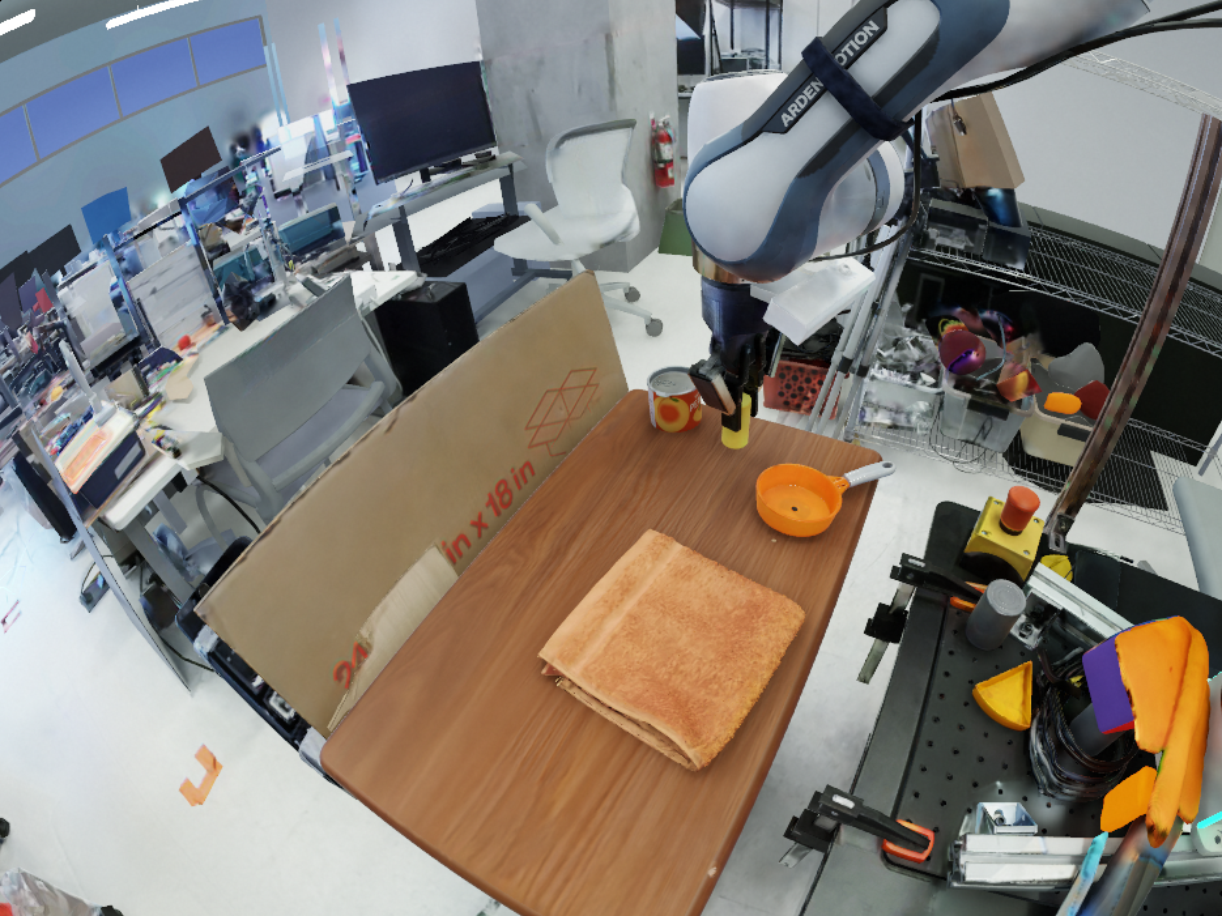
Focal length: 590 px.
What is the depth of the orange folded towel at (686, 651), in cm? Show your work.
Real size ≈ 16.9 cm
Opposite edges: (588, 592), (759, 696)
Apparent size = sqrt((759 - 588)^2 + (696 - 592)^2) = 200 px
Depth = focal length * real size / apparent size = 590 * 16.9 / 200 = 49.9 cm
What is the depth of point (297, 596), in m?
0.42
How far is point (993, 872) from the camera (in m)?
0.34
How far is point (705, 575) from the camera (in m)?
0.53
